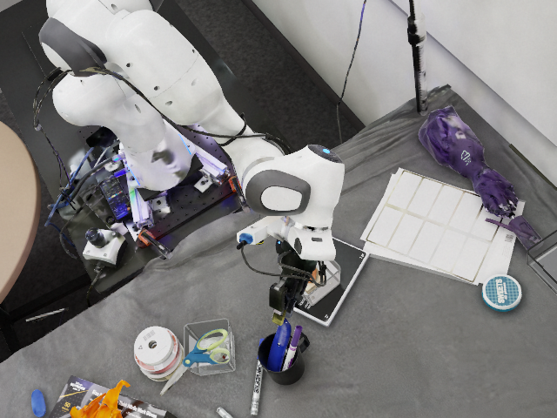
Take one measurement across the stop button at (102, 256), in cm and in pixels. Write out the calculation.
True size ≈ 10.2 cm
Edge pixels: (100, 272), (108, 230)
Size in pixels = sqrt((108 - 100)^2 + (272 - 230)^2) = 43 px
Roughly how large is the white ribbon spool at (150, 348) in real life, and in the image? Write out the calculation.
True size ≈ 8.0 cm
Edge pixels: (141, 361), (166, 330)
Size in pixels = sqrt((166 - 141)^2 + (361 - 330)^2) = 40 px
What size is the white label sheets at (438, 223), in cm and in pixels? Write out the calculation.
True size ≈ 27.7 cm
Edge pixels: (380, 201), (495, 246)
Size in pixels = sqrt((495 - 380)^2 + (246 - 201)^2) = 123 px
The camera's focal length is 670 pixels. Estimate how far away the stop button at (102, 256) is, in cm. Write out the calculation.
Distance from the camera = focal length * true size / size in pixels = 670 * 10.2 / 43 = 158.9 cm
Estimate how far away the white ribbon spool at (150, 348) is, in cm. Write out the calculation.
Distance from the camera = focal length * true size / size in pixels = 670 * 8.0 / 40 = 134.0 cm
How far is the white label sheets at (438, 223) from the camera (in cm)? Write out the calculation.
Distance from the camera = focal length * true size / size in pixels = 670 * 27.7 / 123 = 150.9 cm
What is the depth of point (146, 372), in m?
1.441
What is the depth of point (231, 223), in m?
1.597
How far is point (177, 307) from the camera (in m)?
1.532
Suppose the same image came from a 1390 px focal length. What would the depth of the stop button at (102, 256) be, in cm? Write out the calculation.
Distance from the camera = focal length * true size / size in pixels = 1390 * 10.2 / 43 = 329.7 cm
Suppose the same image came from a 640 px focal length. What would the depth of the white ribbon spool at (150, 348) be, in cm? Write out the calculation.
Distance from the camera = focal length * true size / size in pixels = 640 * 8.0 / 40 = 128.0 cm
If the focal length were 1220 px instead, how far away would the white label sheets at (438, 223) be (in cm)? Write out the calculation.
Distance from the camera = focal length * true size / size in pixels = 1220 * 27.7 / 123 = 274.7 cm
